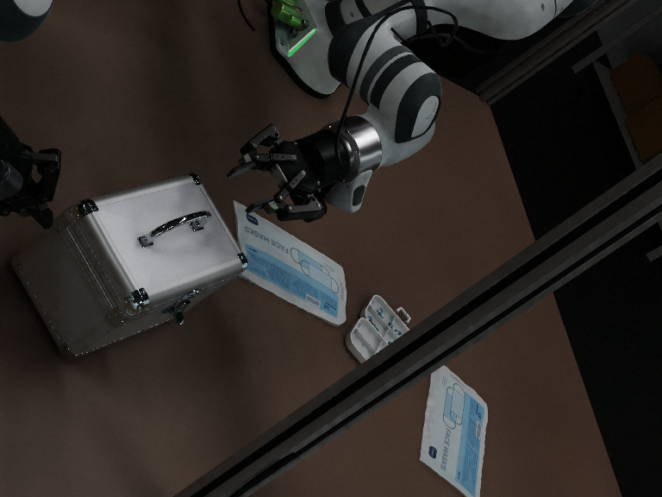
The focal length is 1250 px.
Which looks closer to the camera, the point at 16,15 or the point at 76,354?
the point at 16,15

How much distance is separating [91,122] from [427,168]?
90.6cm

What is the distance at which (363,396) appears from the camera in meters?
1.387

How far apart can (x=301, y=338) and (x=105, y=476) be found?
512mm

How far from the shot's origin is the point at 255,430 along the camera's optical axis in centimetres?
181.3

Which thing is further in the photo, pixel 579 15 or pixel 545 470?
pixel 579 15

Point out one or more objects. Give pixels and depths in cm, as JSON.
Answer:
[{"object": "flat white packet", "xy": [446, 421], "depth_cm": 216.0}]

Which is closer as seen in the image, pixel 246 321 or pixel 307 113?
pixel 246 321

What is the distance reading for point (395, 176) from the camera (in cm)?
248.7

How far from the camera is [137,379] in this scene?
1.694 metres

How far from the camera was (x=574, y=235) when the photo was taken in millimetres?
1240

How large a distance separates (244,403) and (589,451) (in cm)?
94.5

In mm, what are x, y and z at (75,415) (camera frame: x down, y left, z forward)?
(211, 323, 1583)

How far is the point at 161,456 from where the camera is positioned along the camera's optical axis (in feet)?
5.428

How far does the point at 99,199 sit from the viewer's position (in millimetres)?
1569

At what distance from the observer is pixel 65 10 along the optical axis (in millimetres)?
1984

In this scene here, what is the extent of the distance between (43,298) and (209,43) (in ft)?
2.563

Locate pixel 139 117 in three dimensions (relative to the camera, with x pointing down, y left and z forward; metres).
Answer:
(-0.207, 0.304, 1.984)
